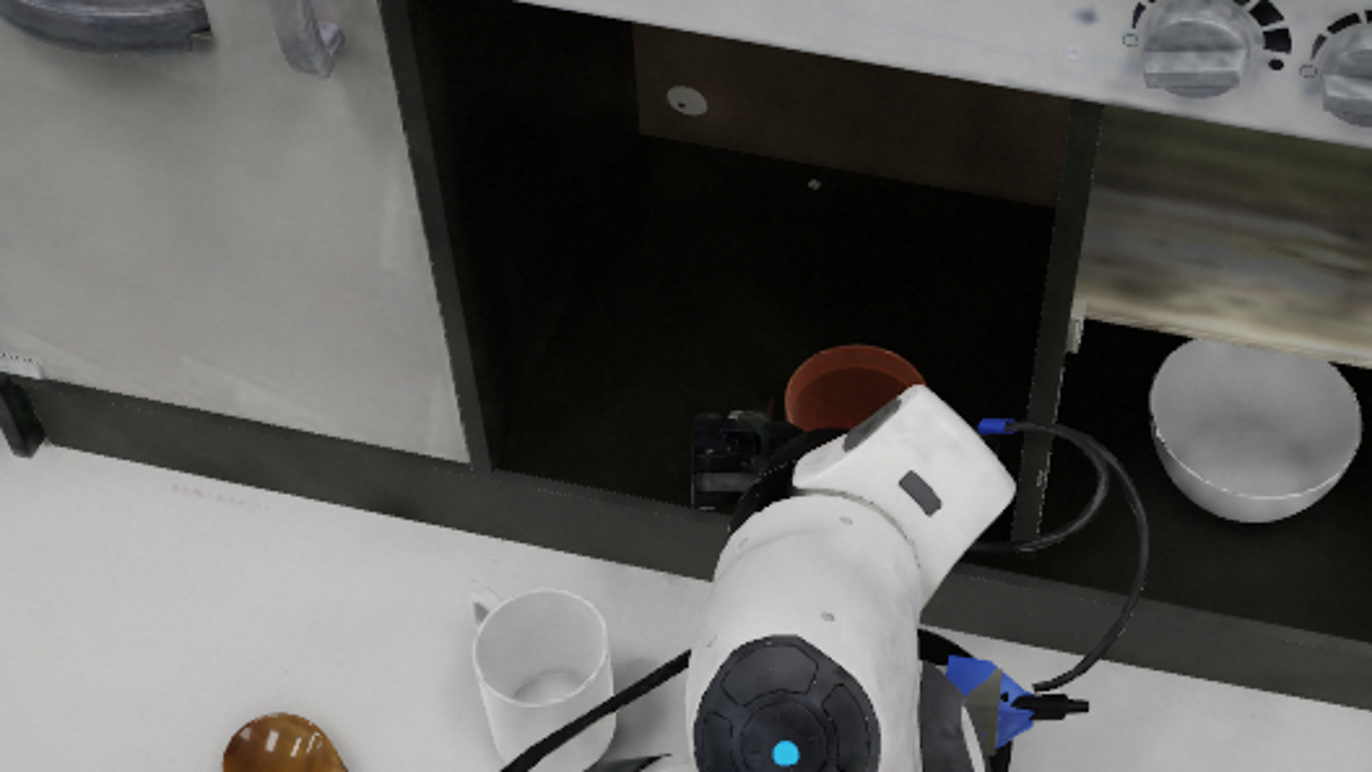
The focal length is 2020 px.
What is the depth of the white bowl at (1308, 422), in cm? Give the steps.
Actual size: about 11.3 cm
Opposite edges: (1148, 417), (1356, 453)
Size in pixels = sqrt((1356 - 1148)^2 + (453 - 417)^2) = 211 px
Depth = focal length * actual size / size in pixels = 2020 * 11.3 / 211 = 108.2 cm
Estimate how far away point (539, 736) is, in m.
1.028
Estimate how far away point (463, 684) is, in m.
1.102
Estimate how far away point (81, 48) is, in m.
0.901
